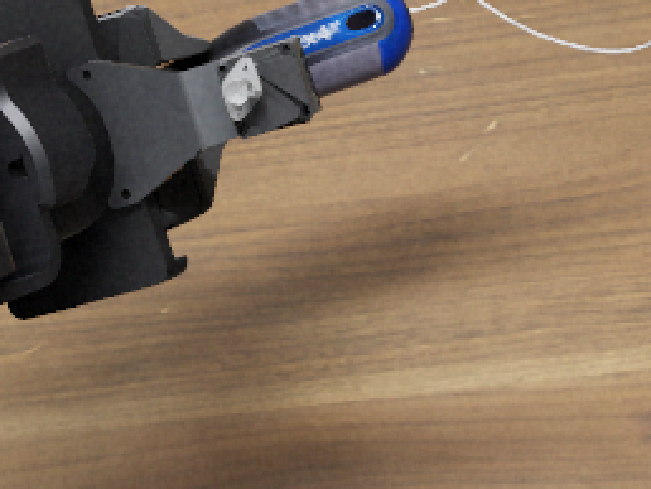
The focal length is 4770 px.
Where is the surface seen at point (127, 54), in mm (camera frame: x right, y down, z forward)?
(-64, -61, 1533)

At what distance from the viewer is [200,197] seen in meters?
1.54

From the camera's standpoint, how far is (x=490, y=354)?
1.75 meters

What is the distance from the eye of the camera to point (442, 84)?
1817 millimetres

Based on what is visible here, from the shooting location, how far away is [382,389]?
1.74 m

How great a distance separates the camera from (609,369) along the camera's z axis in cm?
174.4

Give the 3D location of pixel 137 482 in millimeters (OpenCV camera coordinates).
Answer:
(-67, 86, 1718)

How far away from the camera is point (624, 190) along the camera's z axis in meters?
1.79

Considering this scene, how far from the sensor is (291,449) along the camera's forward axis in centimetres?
172.5

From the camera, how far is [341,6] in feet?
5.31

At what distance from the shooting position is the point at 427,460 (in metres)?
1.72

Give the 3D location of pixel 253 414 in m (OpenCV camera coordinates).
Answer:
(-0.026, 0.062, 1.734)
